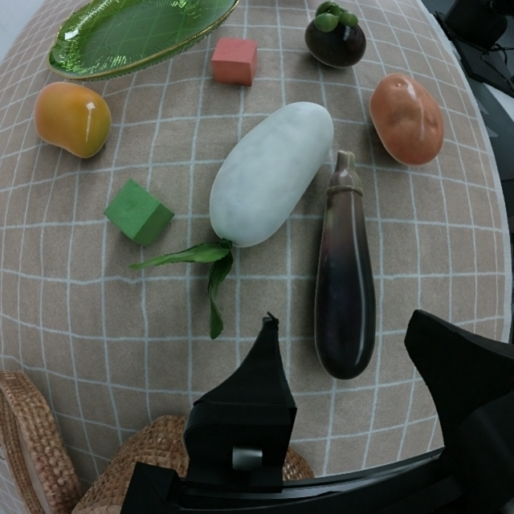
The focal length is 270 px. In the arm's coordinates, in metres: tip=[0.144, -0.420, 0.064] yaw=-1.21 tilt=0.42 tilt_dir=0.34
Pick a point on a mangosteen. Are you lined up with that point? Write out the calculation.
Mangosteen: at (332, 47)
Spot straight below the gripper: (320, 315)
Offset right in the image: about 0.026 m
Offset up in the image: about 0.231 m
Image right, in the arm's axes = (cos(yaw), sin(yaw)) = (cos(-1.21), sin(-1.21)) = (0.353, -0.936)
Image up, in the arm's axes = (-sin(yaw), cos(yaw)) = (0.936, 0.353)
Move = offset right * image right + offset up * image up = 0.026 * (0.353, -0.936) + 0.231 * (0.936, 0.353) = (0.225, 0.057) m
New position = tip + move = (0.144, -0.420) + (0.225, 0.057) = (0.369, -0.363) m
Distance to move = sqrt(0.225^2 + 0.057^2) = 0.232 m
Lined up (within 0.02 m)? 0.232 >= 0.02, so no
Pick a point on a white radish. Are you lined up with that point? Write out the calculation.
White radish: at (260, 188)
Spot straight below the gripper: (320, 315)
Offset right in the image: about -0.040 m
Offset up in the image: about 0.077 m
Image right, in the arm's axes = (cos(yaw), sin(yaw)) = (cos(-1.21), sin(-1.21)) = (0.353, -0.936)
Image up, in the arm's axes = (-sin(yaw), cos(yaw)) = (0.936, 0.353)
Move = offset right * image right + offset up * image up = -0.040 * (0.353, -0.936) + 0.077 * (0.936, 0.353) = (0.058, 0.065) m
New position = tip + move = (0.144, -0.420) + (0.058, 0.065) = (0.202, -0.355) m
Distance to move = sqrt(0.058^2 + 0.065^2) = 0.087 m
Lined up (within 0.02 m)? 0.087 >= 0.02, so no
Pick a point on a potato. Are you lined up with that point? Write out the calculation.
Potato: at (415, 114)
Spot straight below the gripper: (320, 315)
Offset right in the image: about 0.074 m
Offset up in the image: about 0.142 m
Image right, in the arm's axes = (cos(yaw), sin(yaw)) = (cos(-1.21), sin(-1.21)) = (0.353, -0.936)
Image up, in the arm's axes = (-sin(yaw), cos(yaw)) = (0.936, 0.353)
Move = offset right * image right + offset up * image up = 0.074 * (0.353, -0.936) + 0.142 * (0.936, 0.353) = (0.159, -0.019) m
New position = tip + move = (0.144, -0.420) + (0.159, -0.019) = (0.303, -0.439) m
Distance to move = sqrt(0.159^2 + (-0.019)^2) = 0.160 m
Lined up (within 0.02 m)? 0.160 >= 0.02, so no
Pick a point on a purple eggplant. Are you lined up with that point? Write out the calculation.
Purple eggplant: at (344, 272)
Spot straight below the gripper: (320, 315)
Offset right in the image: about 0.015 m
Offset up in the image: about 0.029 m
Image right, in the arm's axes = (cos(yaw), sin(yaw)) = (cos(-1.21), sin(-1.21)) = (0.353, -0.936)
Image up, in the arm's axes = (-sin(yaw), cos(yaw)) = (0.936, 0.353)
Move = offset right * image right + offset up * image up = 0.015 * (0.353, -0.936) + 0.029 * (0.936, 0.353) = (0.032, -0.004) m
New position = tip + move = (0.144, -0.420) + (0.032, -0.004) = (0.176, -0.424) m
Distance to move = sqrt(0.032^2 + (-0.004)^2) = 0.032 m
Lined up (within 0.02 m)? 0.032 >= 0.02, so no
